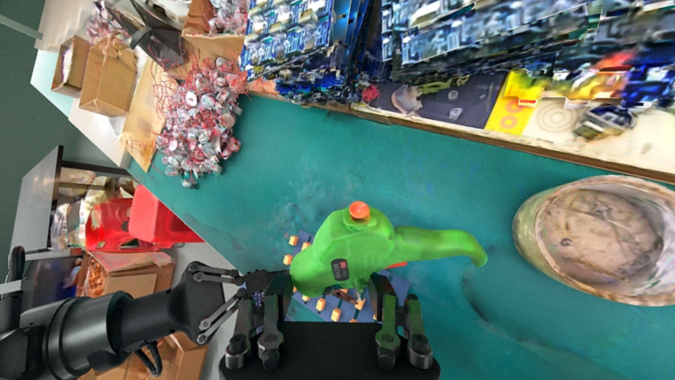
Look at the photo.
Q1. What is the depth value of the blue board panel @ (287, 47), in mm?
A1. 174 mm

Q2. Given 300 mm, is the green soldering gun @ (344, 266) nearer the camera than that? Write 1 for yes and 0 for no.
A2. 1

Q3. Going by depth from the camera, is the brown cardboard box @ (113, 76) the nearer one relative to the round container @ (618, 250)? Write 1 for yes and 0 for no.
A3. 0

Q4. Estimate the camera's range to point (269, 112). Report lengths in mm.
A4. 376 mm

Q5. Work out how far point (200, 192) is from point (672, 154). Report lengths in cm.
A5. 60.0 cm

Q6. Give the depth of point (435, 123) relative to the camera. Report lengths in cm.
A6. 22.6 cm

